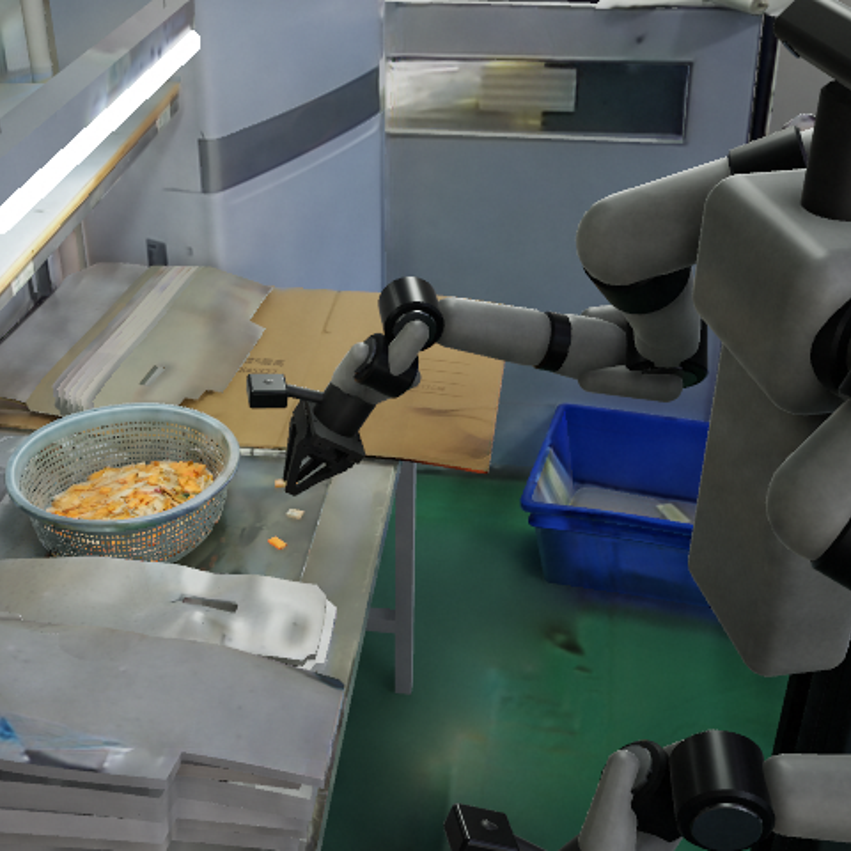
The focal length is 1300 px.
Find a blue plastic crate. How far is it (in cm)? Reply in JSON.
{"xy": [589, 444], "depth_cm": 288.0}
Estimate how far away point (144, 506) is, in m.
1.522
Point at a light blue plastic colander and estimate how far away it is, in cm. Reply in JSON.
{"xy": [224, 438], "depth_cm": 154.7}
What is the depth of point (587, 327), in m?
1.404
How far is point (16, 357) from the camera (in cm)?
188.7
